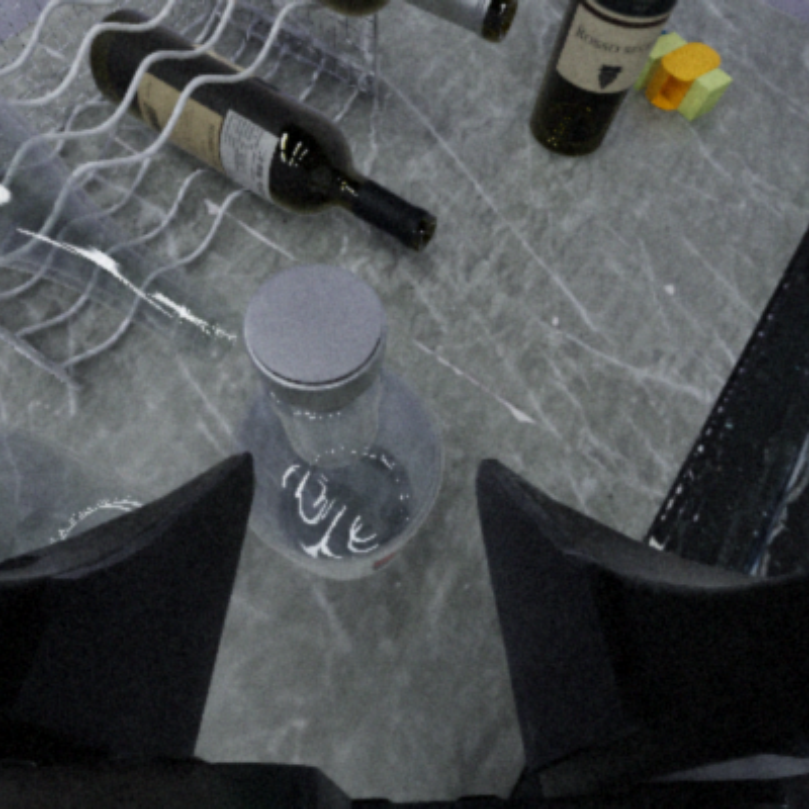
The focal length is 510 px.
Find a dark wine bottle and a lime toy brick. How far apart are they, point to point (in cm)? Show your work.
Dark wine bottle: pixel (621, 37), depth ≈ 36.7 cm
Lime toy brick: pixel (706, 92), depth ≈ 47.2 cm
Gap across the image ≈ 12.7 cm
Depth gap = 47.2 - 36.7 = 10.5 cm
Total distance = √(gap across the image² + depth gap²) = √(12.7² + 10.5²) = 16.5 cm
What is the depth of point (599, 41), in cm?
37.4
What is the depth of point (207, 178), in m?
0.43
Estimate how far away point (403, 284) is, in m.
0.41
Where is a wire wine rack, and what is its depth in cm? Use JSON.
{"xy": [100, 164], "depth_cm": 28.3}
